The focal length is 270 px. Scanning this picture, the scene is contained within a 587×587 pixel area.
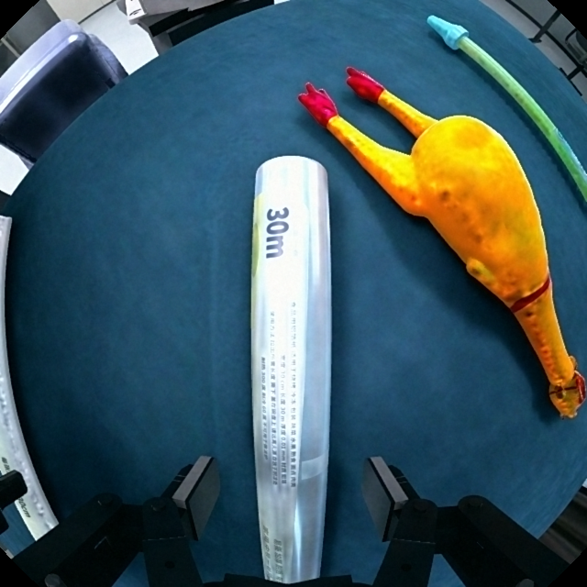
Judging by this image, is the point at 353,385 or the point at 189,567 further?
the point at 353,385

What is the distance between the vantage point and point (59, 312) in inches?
5.63

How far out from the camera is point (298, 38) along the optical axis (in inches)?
6.44

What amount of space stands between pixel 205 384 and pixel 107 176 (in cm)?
16.4

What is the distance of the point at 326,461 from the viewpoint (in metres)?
0.113

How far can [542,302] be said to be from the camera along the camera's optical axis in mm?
111

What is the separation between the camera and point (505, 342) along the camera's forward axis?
0.146 metres

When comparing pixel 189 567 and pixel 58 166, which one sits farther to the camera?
pixel 58 166

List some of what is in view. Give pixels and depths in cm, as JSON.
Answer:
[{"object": "shiny silvery roll", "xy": [293, 468], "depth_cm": 10.3}, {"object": "yellow rubber chicken", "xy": [503, 254], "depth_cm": 10.4}]

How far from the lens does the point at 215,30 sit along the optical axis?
0.540 feet

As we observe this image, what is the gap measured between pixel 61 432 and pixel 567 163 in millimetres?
531

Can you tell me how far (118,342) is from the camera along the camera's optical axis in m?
0.143

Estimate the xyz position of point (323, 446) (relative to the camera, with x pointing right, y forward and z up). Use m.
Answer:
(0.014, 0.111, -0.072)

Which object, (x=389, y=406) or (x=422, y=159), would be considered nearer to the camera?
(x=422, y=159)

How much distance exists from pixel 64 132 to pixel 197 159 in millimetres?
170

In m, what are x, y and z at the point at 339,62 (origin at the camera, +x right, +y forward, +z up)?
(0.038, 0.161, 0.191)

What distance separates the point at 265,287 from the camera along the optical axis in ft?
0.370

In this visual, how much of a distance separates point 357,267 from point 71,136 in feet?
0.892
